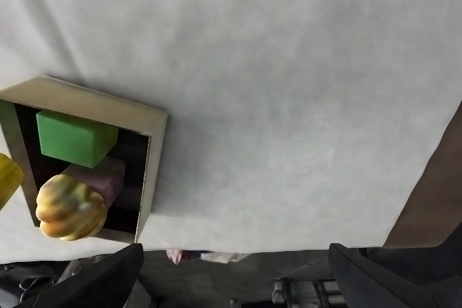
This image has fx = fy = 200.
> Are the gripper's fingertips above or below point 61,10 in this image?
below
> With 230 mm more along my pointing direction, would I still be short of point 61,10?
no
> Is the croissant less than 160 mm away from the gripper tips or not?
no
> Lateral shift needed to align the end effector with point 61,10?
left by 190 mm
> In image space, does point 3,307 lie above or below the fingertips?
below
